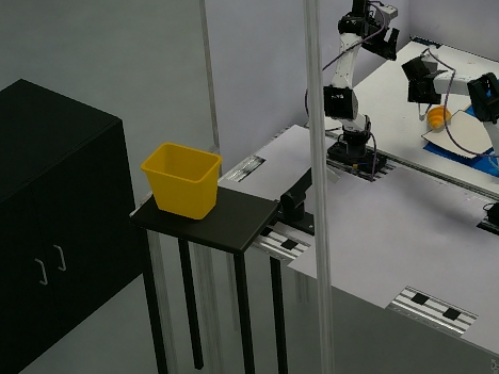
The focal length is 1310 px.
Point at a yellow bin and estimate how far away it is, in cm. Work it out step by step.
Pixel: (174, 192)
Edge pixels: (142, 170), (216, 189)
Span in the image = sqrt((216 - 142)**2 + (189 - 170)**2) = 76 px
Actual span ~ 22.9 cm
Depth = focal length * actual span / span in the image = 1310 * 22.9 / 76 = 394.7 cm
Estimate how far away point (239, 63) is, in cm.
411.2
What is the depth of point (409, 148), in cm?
435.3
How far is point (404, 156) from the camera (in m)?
4.32
